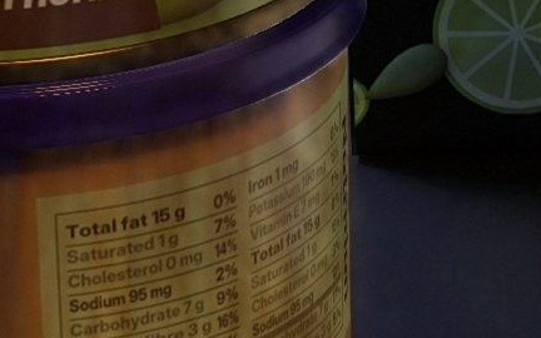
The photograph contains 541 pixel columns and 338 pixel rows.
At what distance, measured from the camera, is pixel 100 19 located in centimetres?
40.2

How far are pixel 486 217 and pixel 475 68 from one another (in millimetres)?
25

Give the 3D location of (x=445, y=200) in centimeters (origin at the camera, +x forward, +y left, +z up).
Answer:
(53.2, -2.5, -0.5)

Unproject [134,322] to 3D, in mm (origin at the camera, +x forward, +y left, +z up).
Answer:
(418, 15, -17)

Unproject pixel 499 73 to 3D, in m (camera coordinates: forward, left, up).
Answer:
(0.540, -0.033, 0.014)

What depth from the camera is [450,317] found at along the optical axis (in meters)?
0.497

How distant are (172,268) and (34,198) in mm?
19

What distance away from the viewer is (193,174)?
1.363 feet

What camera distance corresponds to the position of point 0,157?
407mm

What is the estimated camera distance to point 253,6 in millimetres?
414

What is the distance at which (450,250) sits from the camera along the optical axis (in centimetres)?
51.6

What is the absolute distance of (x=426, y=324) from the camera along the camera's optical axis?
0.495m

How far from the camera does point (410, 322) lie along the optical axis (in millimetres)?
495

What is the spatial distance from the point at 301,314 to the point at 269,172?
0.069 ft

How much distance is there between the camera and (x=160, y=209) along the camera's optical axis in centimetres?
41.5
